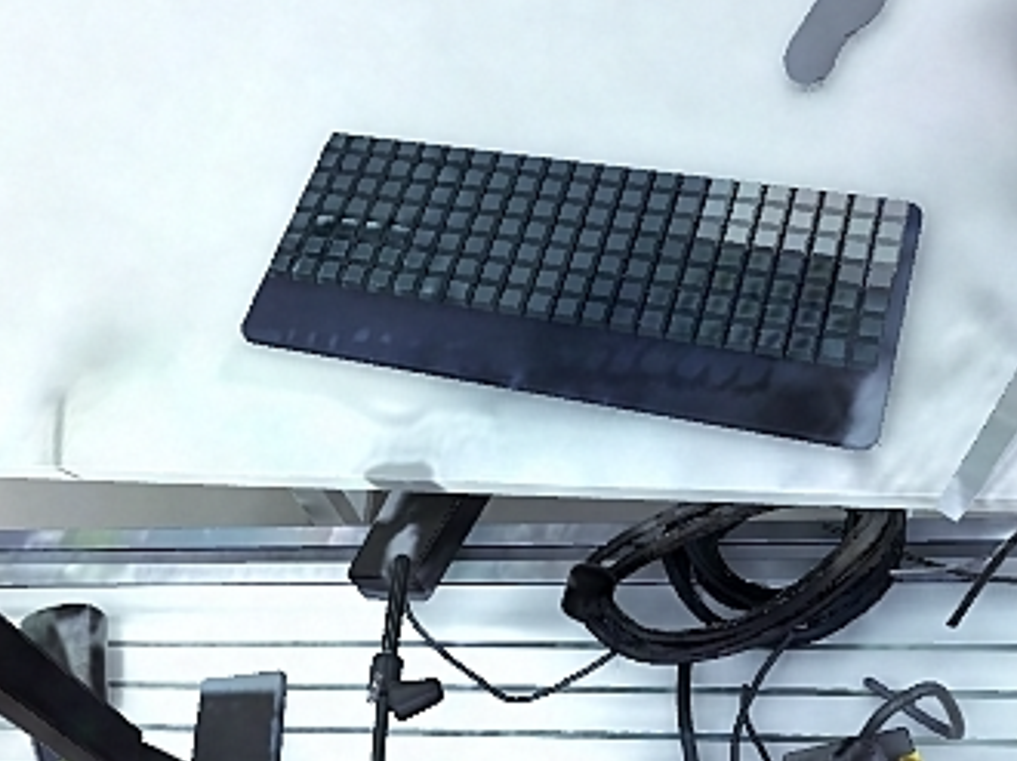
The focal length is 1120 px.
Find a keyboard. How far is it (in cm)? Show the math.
Location: (688, 315)
Endpoints: (289, 221), (899, 329)
Apparent size = √((899 − 289)² + (329 − 221)²) = 619 px
True size ≈ 42.1 cm
Depth = focal length × true size ÷ apparent size = 1120 × 42.1 ÷ 619 = 76.2 cm
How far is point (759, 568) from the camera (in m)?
0.734
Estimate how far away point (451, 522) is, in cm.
73.6
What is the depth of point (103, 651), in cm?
75.9
